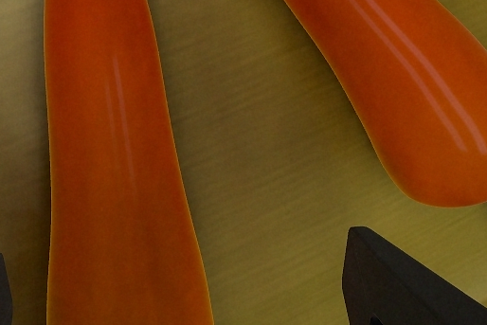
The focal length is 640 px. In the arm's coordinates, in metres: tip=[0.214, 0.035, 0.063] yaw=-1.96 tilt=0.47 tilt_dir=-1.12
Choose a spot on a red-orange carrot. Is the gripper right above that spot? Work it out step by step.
Red-orange carrot: pixel (108, 62)
Spot straight below the gripper: (117, 199)
Error right in the picture ≈ 0.001 m
Error up in the picture ≈ 0.033 m
Picture right, in the arm's axes = (cos(yaw), sin(yaw)) = (cos(-1.96), sin(-1.96)) = (-0.379, -0.925)
Picture up, in the arm's axes = (-sin(yaw), cos(yaw)) = (0.925, -0.379)
Move = error right * picture right + error up * picture up = 0.001 * (-0.379, -0.925) + 0.033 * (0.925, -0.379) = (0.030, -0.013) m
Goal = tip + move = (0.214, 0.035) + (0.030, -0.013) = (0.244, 0.022) m
Length of the move = sqrt(0.030^2 + (-0.013)^2) = 0.033 m
Lined up (within 0.02 m)? 0.033 >= 0.02, so no
